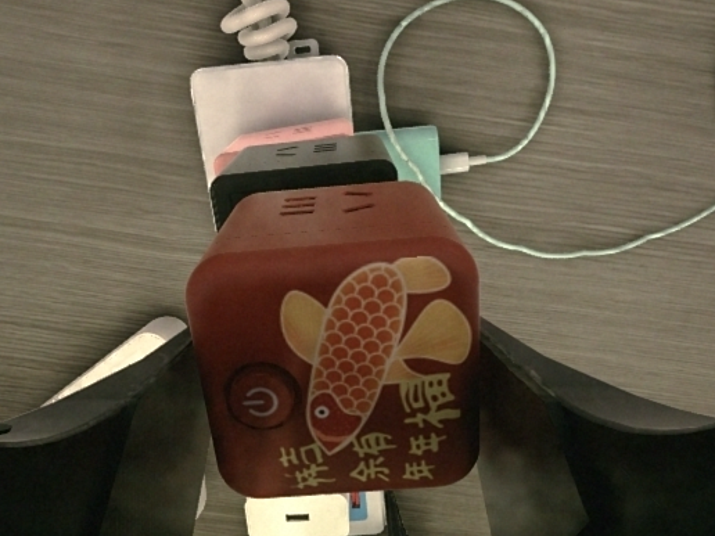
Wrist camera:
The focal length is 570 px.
What distance separates the long white power strip at <241, 92> from the camera?
a. 27.9 cm
b. 19.0 cm
a
which is deeper the spot at <304, 301> or the spot at <646, 504>
a. the spot at <304, 301>
b. the spot at <646, 504>
a
What's the 3D distance the teal usb charger at <424, 136> to the long white power strip at <241, 92>?
a. 9.4 cm
b. 5.0 cm
a
distance camera the dark red cube adapter at <374, 345>
a. 16.5 cm
b. 11.0 cm
c. 24.6 cm
b
By how much does the camera's distance to the teal usb charger at <424, 136> exceed its distance to the spot at <464, 262>?
a. 18.7 cm
b. 30.4 cm
c. 49.3 cm
d. 11.6 cm
a
Find the distance between the spot at <64, 63> and the camera.
a. 15.9 cm
b. 30.0 cm
c. 56.6 cm
b
